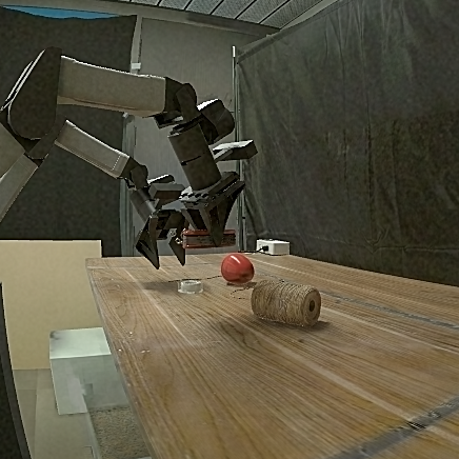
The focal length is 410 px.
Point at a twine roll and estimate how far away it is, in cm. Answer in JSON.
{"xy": [302, 307], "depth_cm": 60.9}
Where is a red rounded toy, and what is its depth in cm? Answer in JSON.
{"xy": [236, 264], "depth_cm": 95.5}
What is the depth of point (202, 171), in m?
0.673
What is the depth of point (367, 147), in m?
1.135
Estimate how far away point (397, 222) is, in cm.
103.2
